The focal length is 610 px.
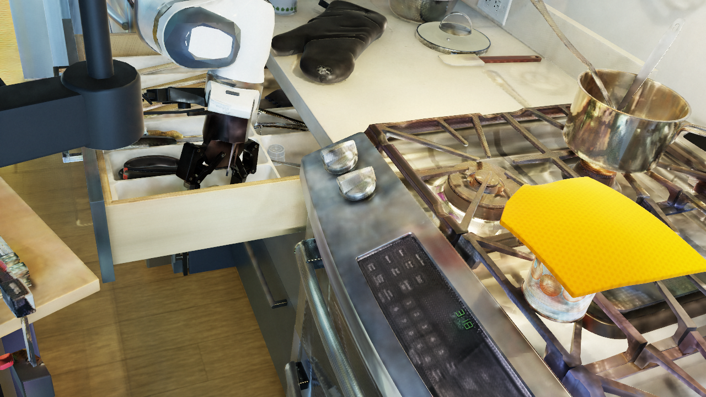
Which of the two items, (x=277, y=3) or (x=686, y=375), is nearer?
(x=686, y=375)

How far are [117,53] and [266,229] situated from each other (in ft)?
2.079

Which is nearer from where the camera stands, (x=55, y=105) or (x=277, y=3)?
(x=55, y=105)

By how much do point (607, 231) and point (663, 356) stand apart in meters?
0.161

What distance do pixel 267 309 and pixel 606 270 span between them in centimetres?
114.6

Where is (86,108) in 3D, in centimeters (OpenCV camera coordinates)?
(-10.4, -3.5, 23.6)

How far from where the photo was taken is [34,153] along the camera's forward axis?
23.2 cm

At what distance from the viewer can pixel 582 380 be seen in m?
0.605

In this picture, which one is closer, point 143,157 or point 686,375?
point 686,375

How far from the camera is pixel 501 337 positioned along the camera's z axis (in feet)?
2.149

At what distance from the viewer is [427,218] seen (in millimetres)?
797

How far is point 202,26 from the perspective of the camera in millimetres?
842

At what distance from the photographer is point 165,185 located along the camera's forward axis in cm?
103.3

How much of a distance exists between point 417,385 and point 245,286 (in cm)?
123.5

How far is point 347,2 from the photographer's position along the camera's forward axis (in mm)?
1397

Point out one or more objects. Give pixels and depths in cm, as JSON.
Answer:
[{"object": "spatula", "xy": [487, 59], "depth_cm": 132.5}, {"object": "mat", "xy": [587, 235], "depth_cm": 59.8}, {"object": "black oven mitt", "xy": [338, 52], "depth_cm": 115.6}, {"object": "range knob", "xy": [345, 159], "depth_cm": 88.9}]

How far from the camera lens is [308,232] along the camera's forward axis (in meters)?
1.024

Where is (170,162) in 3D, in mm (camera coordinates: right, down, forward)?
(-332, -65, 1103)
